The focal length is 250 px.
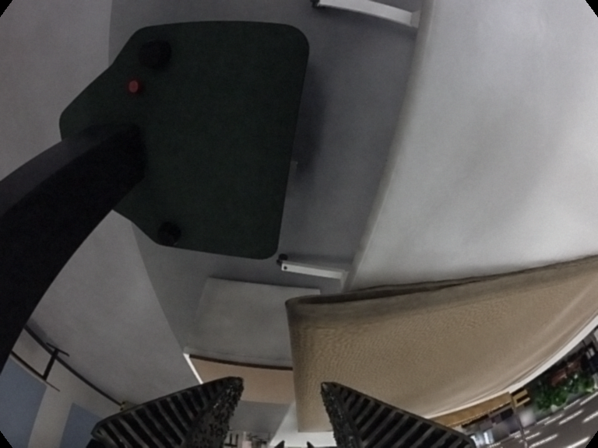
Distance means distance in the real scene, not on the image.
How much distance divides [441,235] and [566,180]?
59mm

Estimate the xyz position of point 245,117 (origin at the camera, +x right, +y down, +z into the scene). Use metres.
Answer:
(-0.111, -0.222, 0.480)

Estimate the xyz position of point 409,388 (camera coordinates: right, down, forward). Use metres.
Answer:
(0.081, 0.121, 0.145)

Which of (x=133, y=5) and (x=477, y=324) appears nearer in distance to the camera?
(x=477, y=324)

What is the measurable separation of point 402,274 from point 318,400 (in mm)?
119

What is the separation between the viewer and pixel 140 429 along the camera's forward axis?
0.04m

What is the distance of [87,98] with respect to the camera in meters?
0.41

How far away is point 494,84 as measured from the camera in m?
0.04

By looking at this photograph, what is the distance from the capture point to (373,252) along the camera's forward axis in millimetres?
69

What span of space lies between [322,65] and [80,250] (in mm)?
1638

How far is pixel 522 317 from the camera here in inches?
3.77

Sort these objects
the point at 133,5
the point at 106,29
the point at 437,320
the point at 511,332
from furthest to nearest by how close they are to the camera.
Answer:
the point at 106,29 > the point at 133,5 > the point at 511,332 > the point at 437,320

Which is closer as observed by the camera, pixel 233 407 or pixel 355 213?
pixel 233 407

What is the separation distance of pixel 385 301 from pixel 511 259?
5.7 centimetres

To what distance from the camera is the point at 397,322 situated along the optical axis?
0.268 feet

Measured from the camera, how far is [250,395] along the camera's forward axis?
110.1 cm

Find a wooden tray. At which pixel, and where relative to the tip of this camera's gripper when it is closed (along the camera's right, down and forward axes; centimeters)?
(483, 407), offset (38.5, 32.5, 23.7)

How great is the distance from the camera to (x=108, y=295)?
54.24 inches
